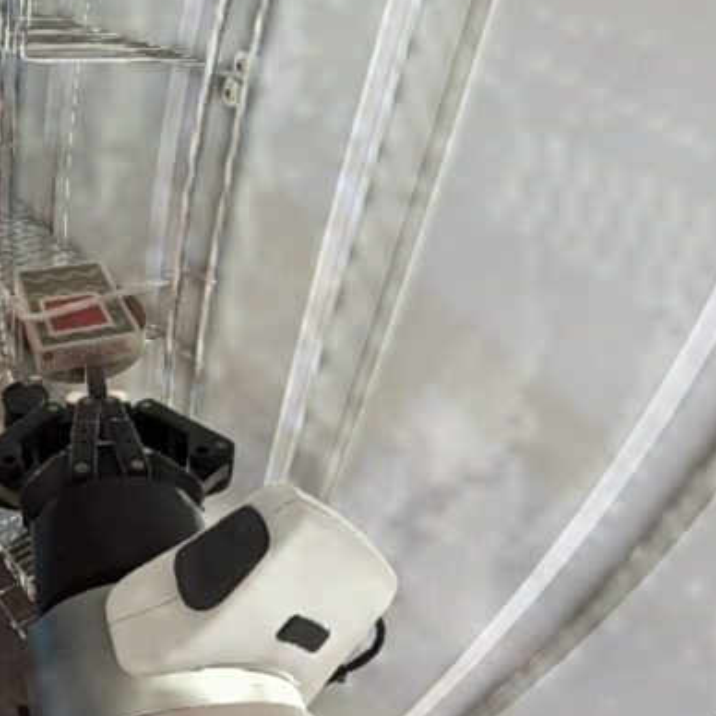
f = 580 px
Operator: How far is the spot at pixel (x=59, y=52) from me, looking through this camera?
Robot: about 0.236 metres
Operator: How far is the spot at pixel (x=331, y=139) from me, looking through this camera?
Robot: about 0.265 metres
Operator: How far is the spot at pixel (x=495, y=65) from me, looking through this camera?
Robot: about 0.210 metres
Operator: How far is the spot at pixel (x=279, y=554) from me, looking through this camera?
Robot: about 0.142 metres
